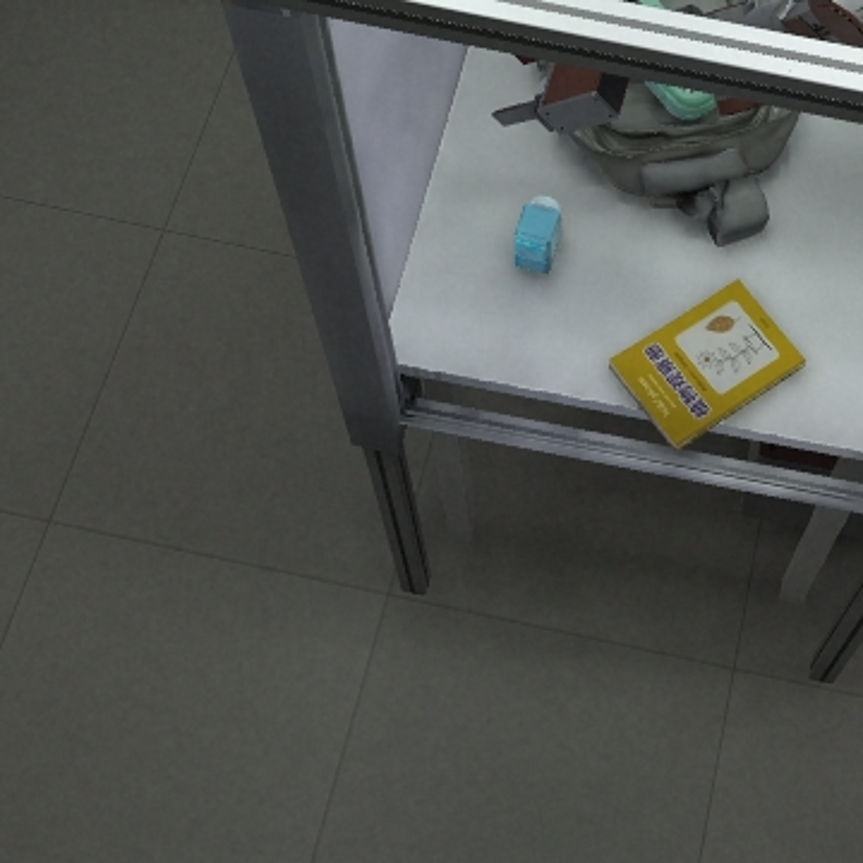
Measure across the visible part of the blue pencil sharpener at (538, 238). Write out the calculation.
True span: about 9.9 cm
Edge pixels: (538, 196), (538, 272)
Apparent span = 272 - 196 = 76 px
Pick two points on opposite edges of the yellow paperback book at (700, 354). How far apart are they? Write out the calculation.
True span: about 14.5 cm
Edge pixels: (677, 319), (738, 409)
Apparent span = sqrt((738 - 677)^2 + (409 - 319)^2) = 109 px
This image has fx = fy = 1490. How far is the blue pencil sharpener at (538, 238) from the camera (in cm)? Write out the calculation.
Distance from the camera = focal length * true span / apparent span = 1490 * 9.9 / 76 = 194.1 cm
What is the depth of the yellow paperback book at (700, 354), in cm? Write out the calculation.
Distance from the camera = focal length * true span / apparent span = 1490 * 14.5 / 109 = 198.2 cm
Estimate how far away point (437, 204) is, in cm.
198.7
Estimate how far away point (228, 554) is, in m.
2.547
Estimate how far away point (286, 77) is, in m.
1.238
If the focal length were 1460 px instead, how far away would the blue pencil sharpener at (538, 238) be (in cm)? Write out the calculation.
Distance from the camera = focal length * true span / apparent span = 1460 * 9.9 / 76 = 190.2 cm
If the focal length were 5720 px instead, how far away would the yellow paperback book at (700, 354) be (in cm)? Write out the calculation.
Distance from the camera = focal length * true span / apparent span = 5720 * 14.5 / 109 = 760.9 cm
